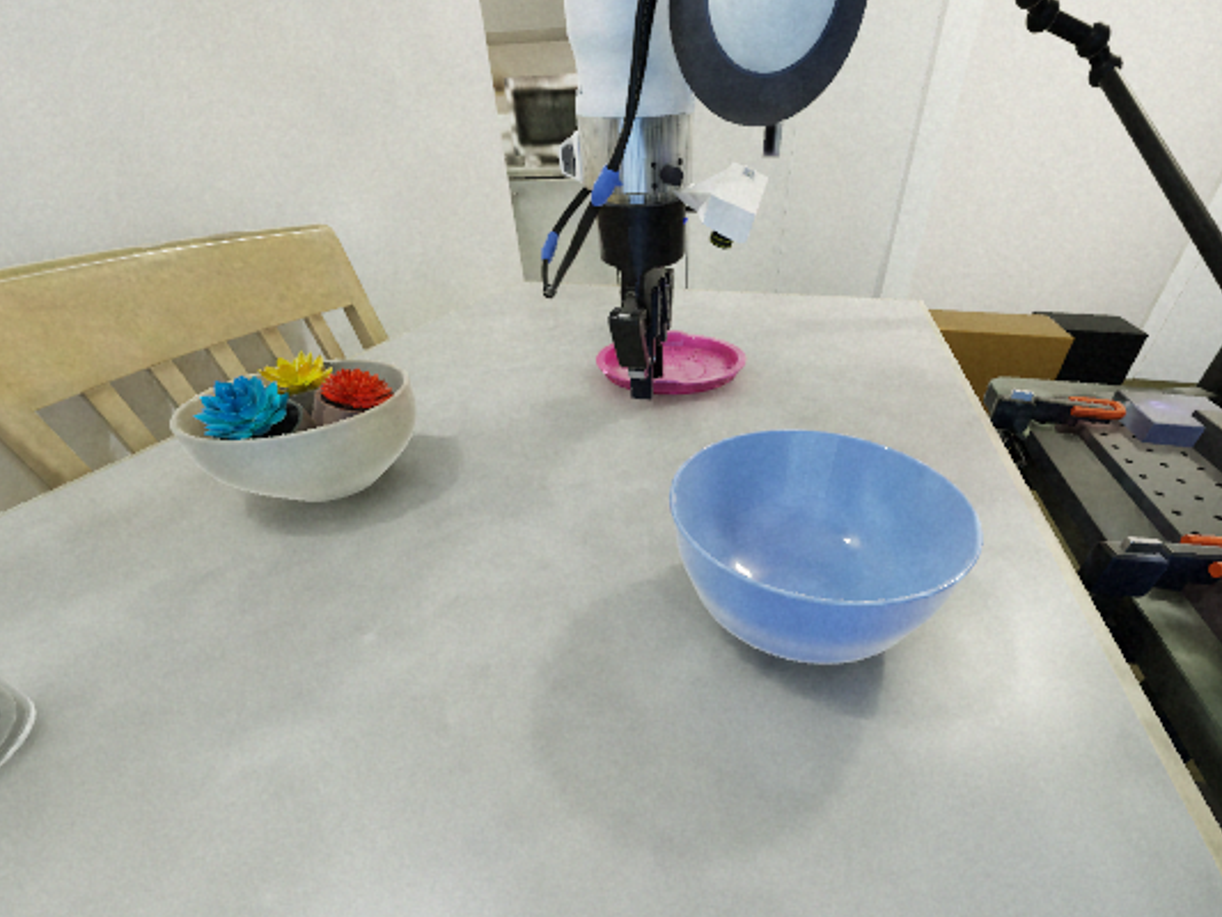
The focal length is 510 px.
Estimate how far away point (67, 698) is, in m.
0.252
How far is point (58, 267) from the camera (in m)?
0.447
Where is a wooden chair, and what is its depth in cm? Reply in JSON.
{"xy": [3, 347], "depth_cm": 40.8}
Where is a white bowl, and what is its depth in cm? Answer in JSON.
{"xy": [347, 466], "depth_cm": 34.7}
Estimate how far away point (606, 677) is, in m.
0.257
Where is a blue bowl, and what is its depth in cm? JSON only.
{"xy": [794, 574], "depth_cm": 31.0}
